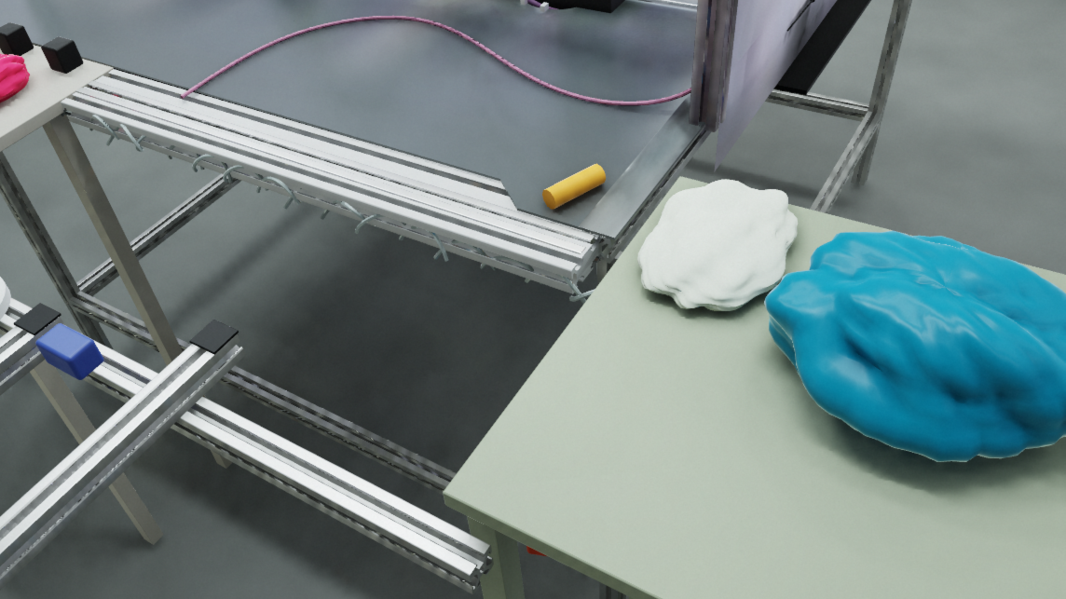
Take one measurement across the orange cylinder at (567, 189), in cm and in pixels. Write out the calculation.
Physical span ≈ 6.5 cm
Opposite edges: (544, 201), (603, 171)
Apparent span = sqrt((603 - 544)^2 + (201 - 171)^2) = 66 px
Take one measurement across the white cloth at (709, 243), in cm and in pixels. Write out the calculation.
Physical span ≈ 11.4 cm
Opposite edges: (652, 231), (785, 261)
Apparent span = sqrt((785 - 652)^2 + (261 - 231)^2) = 136 px
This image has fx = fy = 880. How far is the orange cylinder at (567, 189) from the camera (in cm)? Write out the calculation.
Distance = focal length * physical span / apparent span = 880 * 6.5 / 66 = 86.7 cm
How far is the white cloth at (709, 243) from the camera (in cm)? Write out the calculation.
Distance = focal length * physical span / apparent span = 880 * 11.4 / 136 = 73.8 cm
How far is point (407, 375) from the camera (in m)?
1.779
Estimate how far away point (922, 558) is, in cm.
55.2
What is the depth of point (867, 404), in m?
0.583
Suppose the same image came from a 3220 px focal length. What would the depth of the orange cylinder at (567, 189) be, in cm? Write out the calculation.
Distance = focal length * physical span / apparent span = 3220 * 6.5 / 66 = 317.1 cm
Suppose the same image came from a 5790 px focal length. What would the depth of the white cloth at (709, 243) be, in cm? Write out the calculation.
Distance = focal length * physical span / apparent span = 5790 * 11.4 / 136 = 485.3 cm
